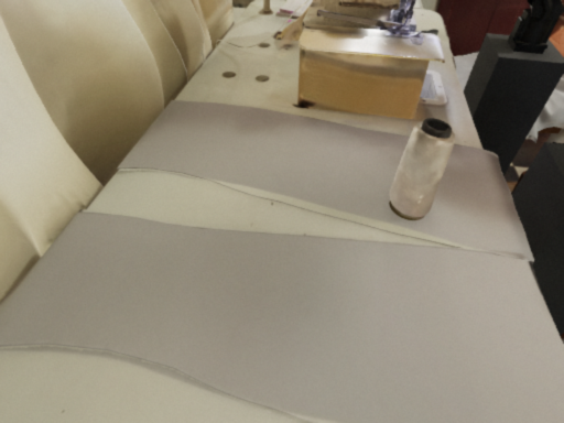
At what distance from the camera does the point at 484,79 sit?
86.5cm

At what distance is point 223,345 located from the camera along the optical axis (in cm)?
32.6

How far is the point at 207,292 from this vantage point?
1.198ft

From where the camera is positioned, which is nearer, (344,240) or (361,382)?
(361,382)

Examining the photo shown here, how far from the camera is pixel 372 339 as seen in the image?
1.092 ft

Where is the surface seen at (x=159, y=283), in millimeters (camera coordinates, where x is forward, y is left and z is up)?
(371, 122, -72)

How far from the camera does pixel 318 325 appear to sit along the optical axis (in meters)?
0.342

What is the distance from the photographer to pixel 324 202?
465 millimetres

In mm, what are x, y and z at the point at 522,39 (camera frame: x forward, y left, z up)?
(810, -523, 375)

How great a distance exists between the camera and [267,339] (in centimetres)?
33.1

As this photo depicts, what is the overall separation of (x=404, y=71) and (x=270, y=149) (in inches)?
9.37

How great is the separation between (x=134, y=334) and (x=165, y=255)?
9.2cm

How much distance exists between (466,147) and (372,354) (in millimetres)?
377

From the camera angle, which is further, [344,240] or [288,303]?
[344,240]

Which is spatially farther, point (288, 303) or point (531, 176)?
point (531, 176)

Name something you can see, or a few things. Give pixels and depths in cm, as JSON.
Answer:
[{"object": "beige overlock sewing machine", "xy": [386, 54], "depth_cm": 54.8}]

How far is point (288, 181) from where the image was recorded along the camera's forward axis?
1.614ft

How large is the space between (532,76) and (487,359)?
2.444 ft
